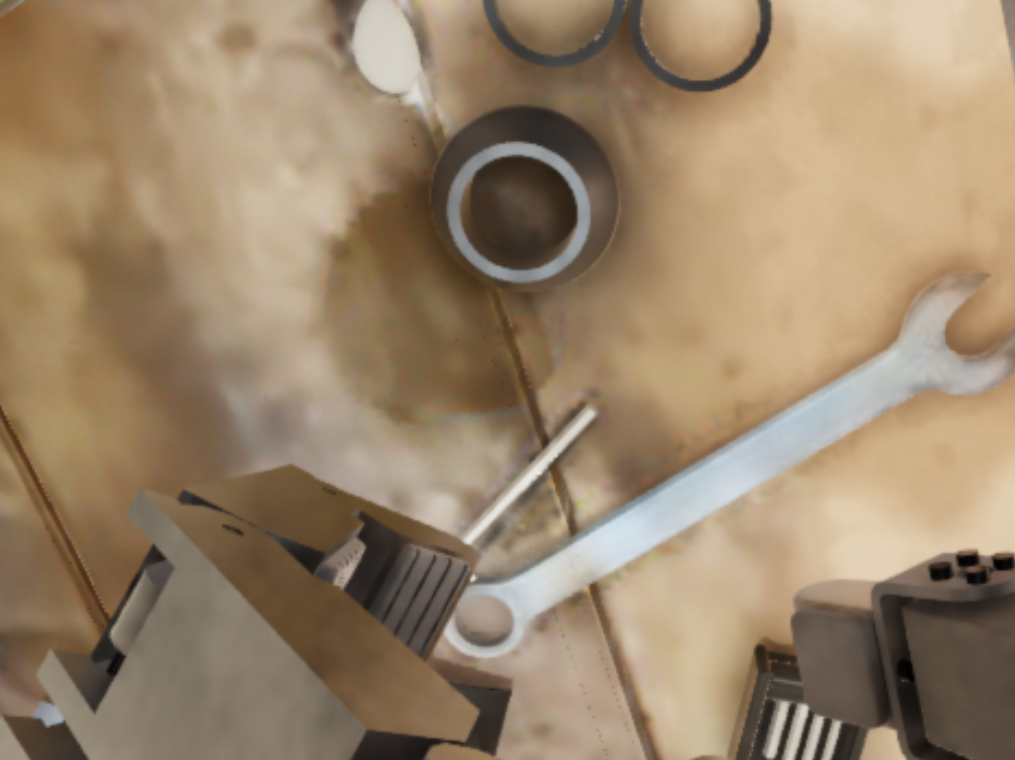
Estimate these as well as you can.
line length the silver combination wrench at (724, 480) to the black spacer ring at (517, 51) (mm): 127
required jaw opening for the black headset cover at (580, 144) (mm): 48
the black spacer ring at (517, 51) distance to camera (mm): 278
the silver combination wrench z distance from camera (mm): 314
